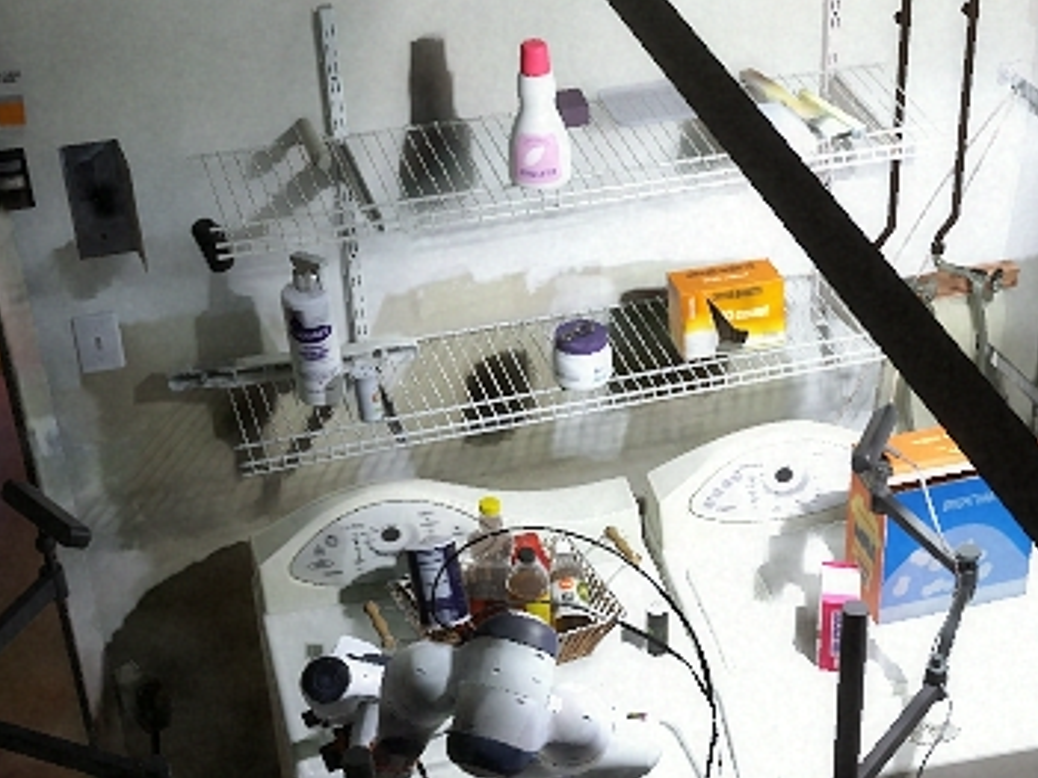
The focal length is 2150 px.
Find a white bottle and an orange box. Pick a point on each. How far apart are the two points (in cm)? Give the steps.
White bottle: pixel (326, 380), depth ≈ 354.7 cm
Orange box: pixel (743, 294), depth ≈ 363.5 cm
Gap in the image plane ≈ 70.7 cm
Depth gap = 363.5 - 354.7 = 8.8 cm
Straight-line distance = √(gap in the image plane² + depth gap²) = √(70.7² + 8.8²) = 71.2 cm
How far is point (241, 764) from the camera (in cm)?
424.8
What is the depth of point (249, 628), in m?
4.056
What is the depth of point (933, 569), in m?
3.600
